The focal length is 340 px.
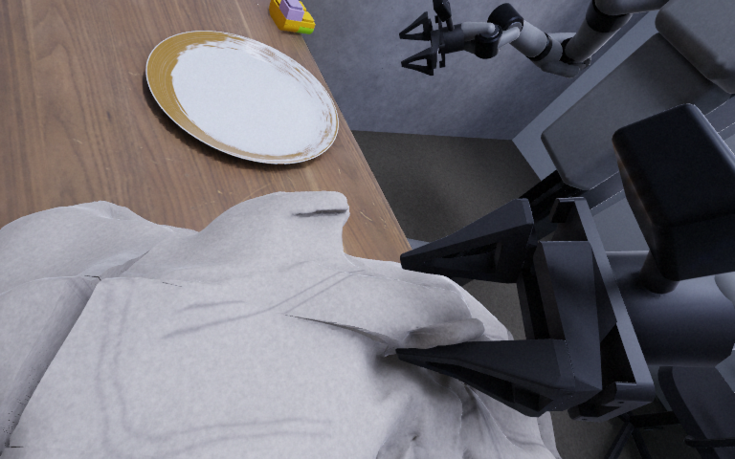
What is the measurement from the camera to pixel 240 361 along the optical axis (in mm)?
142

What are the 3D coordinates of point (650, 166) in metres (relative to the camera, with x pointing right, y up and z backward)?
(0.085, 0.019, -0.103)

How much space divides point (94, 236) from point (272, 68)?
449 millimetres

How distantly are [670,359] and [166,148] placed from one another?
1.554ft

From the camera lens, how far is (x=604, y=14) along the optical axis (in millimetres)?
698

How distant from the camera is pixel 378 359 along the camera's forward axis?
19.1 cm

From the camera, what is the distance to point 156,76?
43.3 centimetres

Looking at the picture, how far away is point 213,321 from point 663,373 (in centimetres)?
188.5

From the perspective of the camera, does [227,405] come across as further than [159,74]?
No

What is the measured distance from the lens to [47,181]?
32.5 centimetres

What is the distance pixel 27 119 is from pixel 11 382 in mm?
361

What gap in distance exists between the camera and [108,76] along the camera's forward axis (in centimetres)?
41.7

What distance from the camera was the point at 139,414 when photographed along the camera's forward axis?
119 mm

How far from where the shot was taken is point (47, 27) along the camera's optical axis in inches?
16.30

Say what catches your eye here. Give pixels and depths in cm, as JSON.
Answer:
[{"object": "white plate", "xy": [206, 92], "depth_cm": 47.4}]

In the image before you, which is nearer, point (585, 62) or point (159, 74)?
point (159, 74)

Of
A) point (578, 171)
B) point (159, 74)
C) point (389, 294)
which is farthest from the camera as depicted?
point (578, 171)

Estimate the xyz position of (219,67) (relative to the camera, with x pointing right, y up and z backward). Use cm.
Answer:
(-22.1, 24.2, -51.2)
